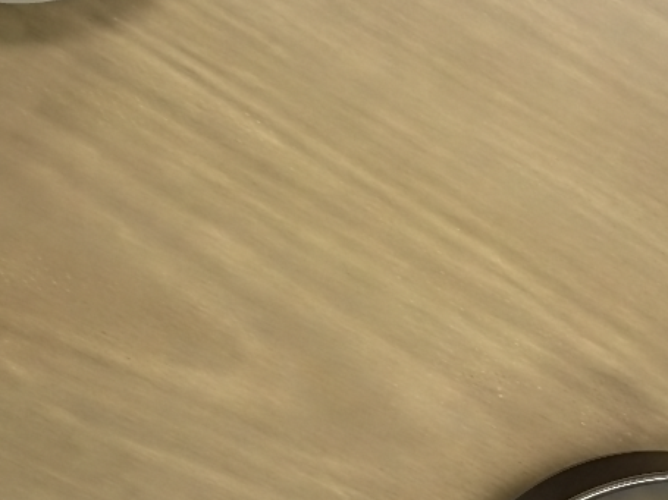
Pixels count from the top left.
Let me know the depth of the spot at (103, 267).
[a] 17.7 centimetres
[b] 34.5 centimetres
[b] 34.5 centimetres
What's the depth to the spot at (410, 3)?
[a] 33.8 centimetres
[b] 71.0 centimetres
[a] 33.8 centimetres
Work out how far the spot at (21, 241) is from the camera's viewpoint.
[a] 34.2 centimetres
[b] 19.2 centimetres
[a] 34.2 centimetres
Looking at this photo, what's the depth of the spot at (532, 455)?
[a] 74.1 centimetres
[b] 150.6 centimetres
[c] 306.0 centimetres
[d] 36.5 centimetres
[d] 36.5 centimetres
Quick one: depth of the spot at (71, 104)?
[a] 69.7 centimetres
[b] 33.6 centimetres
[c] 144.7 centimetres
[b] 33.6 centimetres
What is the depth value of the spot at (607, 490)?
[a] 68.3 centimetres
[b] 33.3 centimetres
[b] 33.3 centimetres
What's the camera's distance to the spot at (175, 142)?
[a] 34.0 centimetres
[b] 73.3 centimetres
[c] 23.1 centimetres
[d] 49.9 centimetres
[a] 34.0 centimetres
